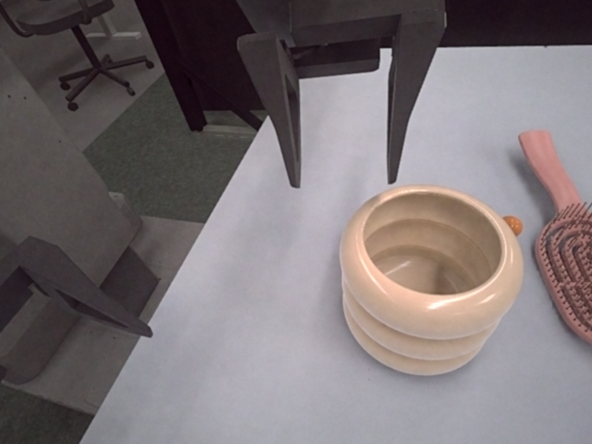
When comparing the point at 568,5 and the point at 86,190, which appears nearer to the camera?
the point at 86,190

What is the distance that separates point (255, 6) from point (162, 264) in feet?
2.662

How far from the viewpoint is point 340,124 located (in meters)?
0.447

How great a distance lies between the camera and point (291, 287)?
0.979ft

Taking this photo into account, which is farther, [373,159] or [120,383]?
[373,159]

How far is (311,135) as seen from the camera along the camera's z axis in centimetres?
44.0

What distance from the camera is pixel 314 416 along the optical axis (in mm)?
231

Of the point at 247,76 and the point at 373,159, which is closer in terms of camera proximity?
the point at 373,159

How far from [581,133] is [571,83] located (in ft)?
0.358

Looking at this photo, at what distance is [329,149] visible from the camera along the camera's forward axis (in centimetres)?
41.6

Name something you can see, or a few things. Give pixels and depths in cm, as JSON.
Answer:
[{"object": "cream ringed cup", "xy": [404, 251], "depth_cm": 28.9}, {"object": "pink hairbrush", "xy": [535, 143], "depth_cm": 33.6}]

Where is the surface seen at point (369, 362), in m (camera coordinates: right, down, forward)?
(0.055, 0.104, 0.249)

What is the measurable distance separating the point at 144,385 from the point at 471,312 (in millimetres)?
238

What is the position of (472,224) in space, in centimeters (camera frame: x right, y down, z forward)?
(11.9, 0.2, 22.9)

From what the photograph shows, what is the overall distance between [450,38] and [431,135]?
1.109 m

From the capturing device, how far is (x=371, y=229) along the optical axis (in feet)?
0.801

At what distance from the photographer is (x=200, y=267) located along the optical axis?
0.326 metres

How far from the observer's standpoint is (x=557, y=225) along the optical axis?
0.286 meters
